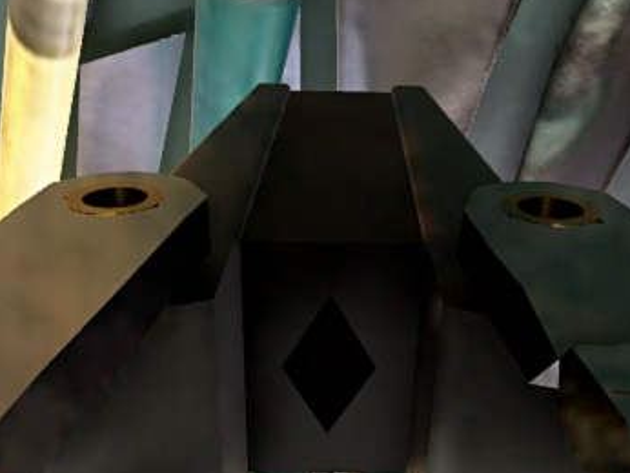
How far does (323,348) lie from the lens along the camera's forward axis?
0.074 metres

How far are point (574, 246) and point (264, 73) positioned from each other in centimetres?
14.4

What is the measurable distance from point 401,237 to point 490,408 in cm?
1.6

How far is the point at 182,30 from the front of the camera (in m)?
0.198

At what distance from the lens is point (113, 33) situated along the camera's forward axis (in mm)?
199

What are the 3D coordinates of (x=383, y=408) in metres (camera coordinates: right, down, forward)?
(0.006, 0.014, 0.062)

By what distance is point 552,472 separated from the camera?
0.049m

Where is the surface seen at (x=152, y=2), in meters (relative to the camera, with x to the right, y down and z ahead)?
(-0.039, -0.056, 0.193)

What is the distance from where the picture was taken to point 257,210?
63 millimetres

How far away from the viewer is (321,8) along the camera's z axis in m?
0.194

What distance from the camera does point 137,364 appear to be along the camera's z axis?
47 millimetres

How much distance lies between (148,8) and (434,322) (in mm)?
164

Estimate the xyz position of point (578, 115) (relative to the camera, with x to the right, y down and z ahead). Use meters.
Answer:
(0.068, -0.031, 0.203)

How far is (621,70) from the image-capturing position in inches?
7.58

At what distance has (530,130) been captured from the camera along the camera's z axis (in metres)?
0.215

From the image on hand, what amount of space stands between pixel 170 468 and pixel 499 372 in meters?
0.022

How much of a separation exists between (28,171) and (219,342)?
0.145 m
